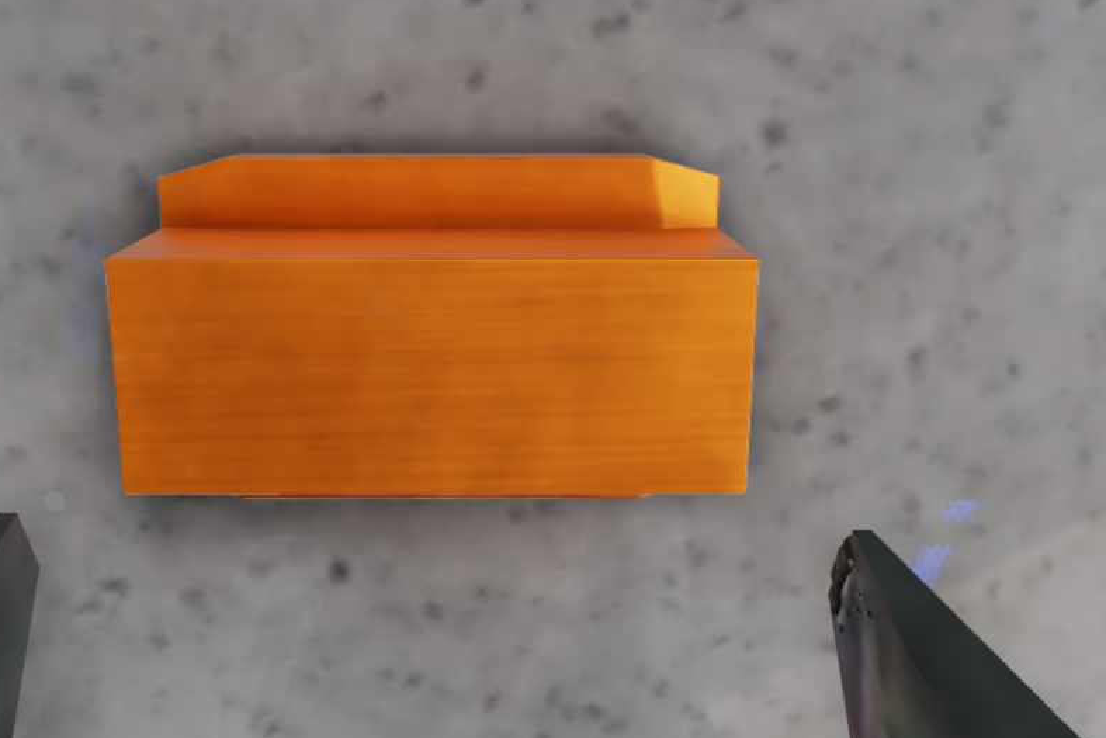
Q1. the orange block how wide
A1. 3.6 centimetres.

Q2. How long is the orange block in actual size?
A2. 6.0 centimetres.

Q3. What's the depth to the orange block?
A3. 11.1 centimetres.

